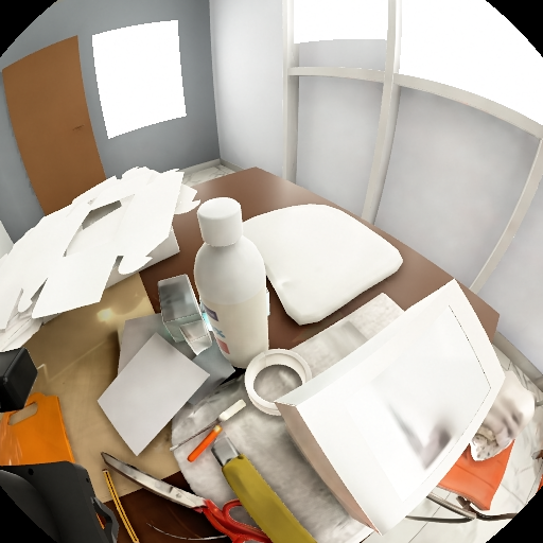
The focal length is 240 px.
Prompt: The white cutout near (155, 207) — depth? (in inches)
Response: 10.7 inches

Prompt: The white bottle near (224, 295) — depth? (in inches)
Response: 6.1 inches

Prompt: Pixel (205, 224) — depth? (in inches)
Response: 5.2 inches

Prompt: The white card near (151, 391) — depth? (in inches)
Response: 7.8 inches

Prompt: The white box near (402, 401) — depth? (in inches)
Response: 4.7 inches

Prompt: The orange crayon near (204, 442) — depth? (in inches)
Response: 6.8 inches

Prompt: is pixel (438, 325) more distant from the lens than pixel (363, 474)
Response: yes

